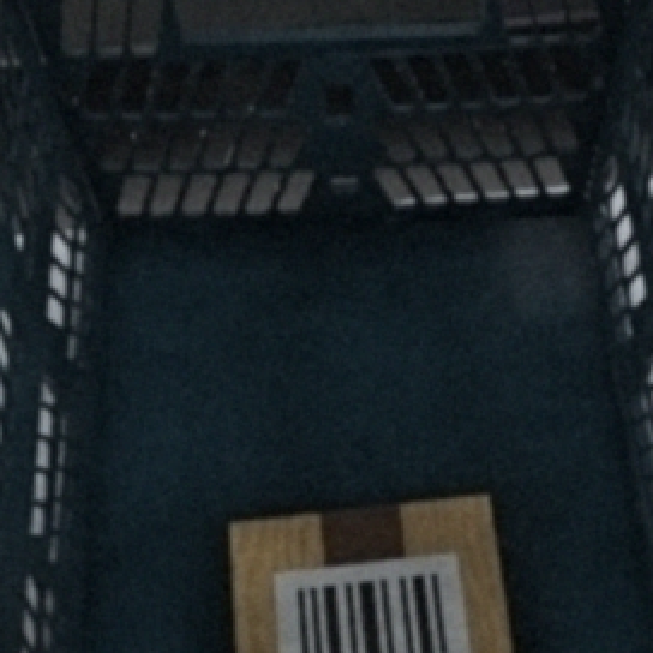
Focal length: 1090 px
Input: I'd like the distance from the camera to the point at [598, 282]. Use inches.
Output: 16.2 inches.
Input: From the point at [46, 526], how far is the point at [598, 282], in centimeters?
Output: 21.7 centimeters.
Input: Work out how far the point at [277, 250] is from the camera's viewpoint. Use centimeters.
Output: 43.3 centimeters.
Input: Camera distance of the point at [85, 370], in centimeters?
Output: 39.8 centimeters.
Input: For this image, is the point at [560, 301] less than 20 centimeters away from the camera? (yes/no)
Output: No.
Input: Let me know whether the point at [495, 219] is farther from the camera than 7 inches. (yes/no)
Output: Yes.
